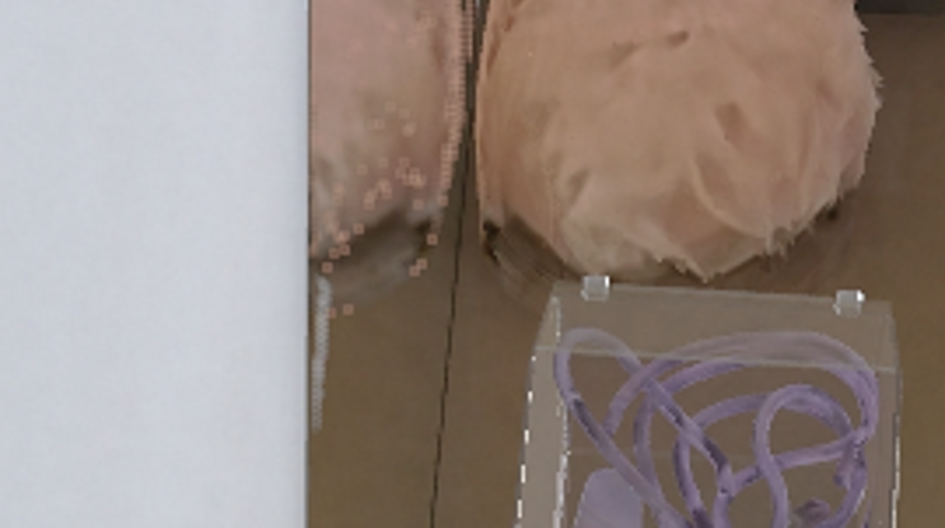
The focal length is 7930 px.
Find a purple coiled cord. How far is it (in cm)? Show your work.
Pixel: (691, 431)
Endpoints: (591, 439), (864, 453)
Apparent span = √((864 - 591)² + (453 - 439)²) = 273 px
Real span ≈ 9.6 cm
Distance = focal length · real span / apparent span = 7930 · 9.6 / 273 = 278.9 cm
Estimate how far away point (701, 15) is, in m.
2.899
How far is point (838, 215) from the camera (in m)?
2.948
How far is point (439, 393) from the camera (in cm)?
283.6
